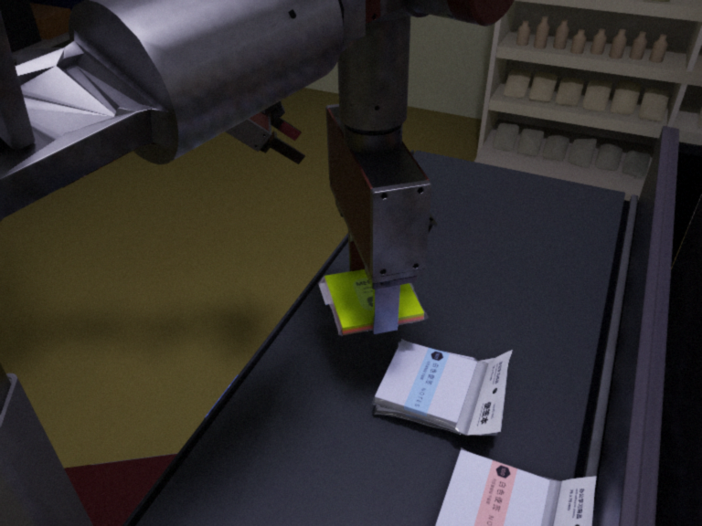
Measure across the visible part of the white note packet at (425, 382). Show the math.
Physical size ≈ 10.9 cm
Opposite edges: (384, 376), (502, 394)
Apparent size = √((502 - 384)² + (394 - 376)²) = 119 px
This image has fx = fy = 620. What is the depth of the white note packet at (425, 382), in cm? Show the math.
Depth = focal length × physical size / apparent size = 620 × 10.9 / 119 = 56.8 cm
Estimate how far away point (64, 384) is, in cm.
211.0
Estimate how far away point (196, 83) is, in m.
0.250
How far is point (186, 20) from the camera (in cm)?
24.7
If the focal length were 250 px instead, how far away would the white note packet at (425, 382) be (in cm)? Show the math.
Depth = focal length × physical size / apparent size = 250 × 10.9 / 119 = 22.9 cm
